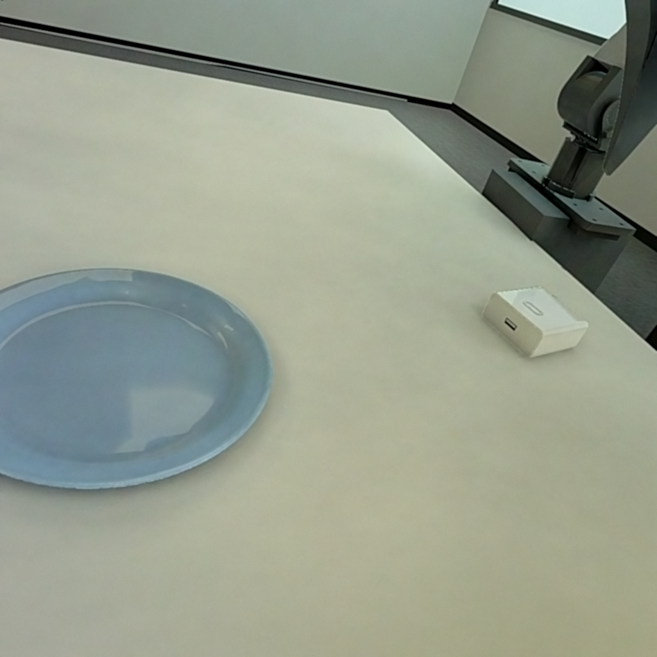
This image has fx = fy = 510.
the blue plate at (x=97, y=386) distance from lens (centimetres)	28
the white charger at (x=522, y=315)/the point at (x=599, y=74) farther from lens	point at (x=599, y=74)
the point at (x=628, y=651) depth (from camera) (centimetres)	24
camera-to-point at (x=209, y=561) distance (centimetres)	22
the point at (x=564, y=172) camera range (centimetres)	63
